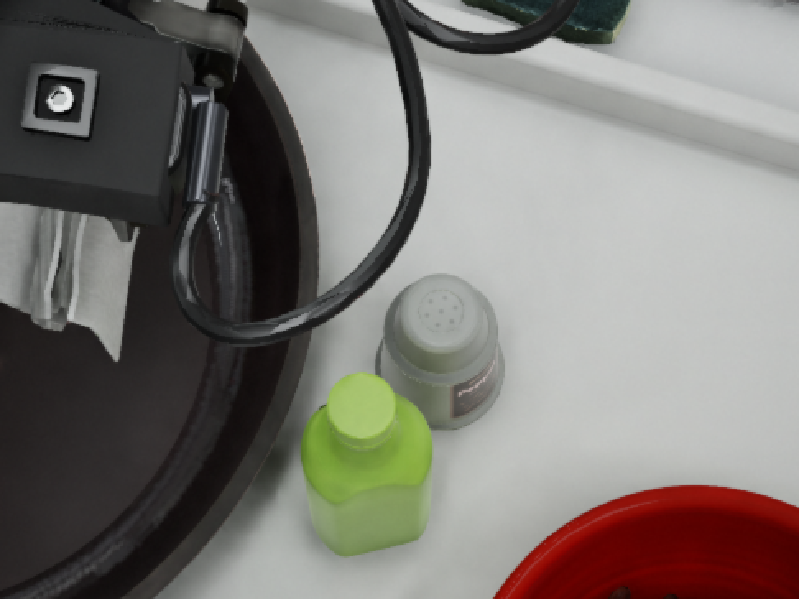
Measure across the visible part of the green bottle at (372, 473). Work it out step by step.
True size ≈ 4.2 cm
Endpoints: (305, 485), (432, 464)
Size in pixels = √((432 - 305)² + (485 - 464)²) = 129 px
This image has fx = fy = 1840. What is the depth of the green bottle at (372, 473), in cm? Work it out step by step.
Depth = focal length · true size / size in pixels = 1840 · 4.2 / 129 = 59.9 cm
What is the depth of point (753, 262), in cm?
69.6
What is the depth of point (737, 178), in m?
0.708
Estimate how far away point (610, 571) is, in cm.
62.9
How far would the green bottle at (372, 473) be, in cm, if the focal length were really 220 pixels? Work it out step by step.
Depth = focal length · true size / size in pixels = 220 · 4.2 / 129 = 7.2 cm
